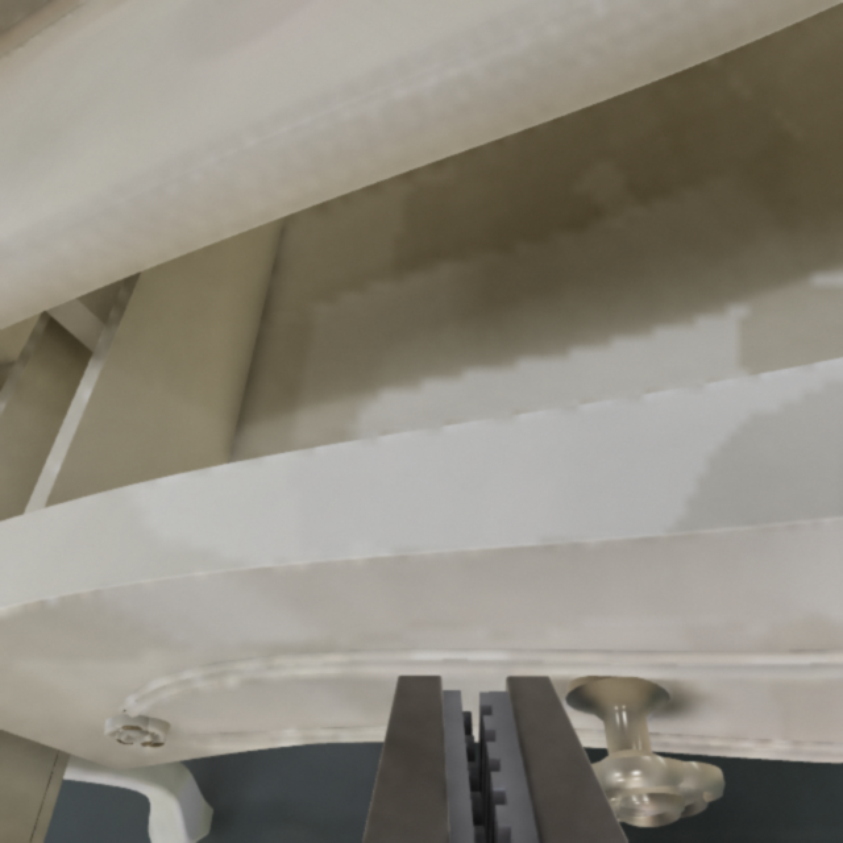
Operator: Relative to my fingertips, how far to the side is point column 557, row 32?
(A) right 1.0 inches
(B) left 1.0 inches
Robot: A
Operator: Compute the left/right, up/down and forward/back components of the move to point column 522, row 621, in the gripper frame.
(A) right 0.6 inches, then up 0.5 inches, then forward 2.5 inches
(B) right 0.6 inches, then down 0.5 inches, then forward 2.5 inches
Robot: B
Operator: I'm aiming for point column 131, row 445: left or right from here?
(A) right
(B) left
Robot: B
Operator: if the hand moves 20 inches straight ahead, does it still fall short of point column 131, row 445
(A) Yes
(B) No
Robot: B
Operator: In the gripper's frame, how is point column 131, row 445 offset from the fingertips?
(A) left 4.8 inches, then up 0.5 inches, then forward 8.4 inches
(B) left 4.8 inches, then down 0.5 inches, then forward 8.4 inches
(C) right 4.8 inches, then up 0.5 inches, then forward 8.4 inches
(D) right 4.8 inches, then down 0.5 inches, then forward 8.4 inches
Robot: B
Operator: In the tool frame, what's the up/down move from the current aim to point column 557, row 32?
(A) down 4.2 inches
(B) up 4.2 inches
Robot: B
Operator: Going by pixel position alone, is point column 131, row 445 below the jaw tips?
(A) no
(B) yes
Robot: A
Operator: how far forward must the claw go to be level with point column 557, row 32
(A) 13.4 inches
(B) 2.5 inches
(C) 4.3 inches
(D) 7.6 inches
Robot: C
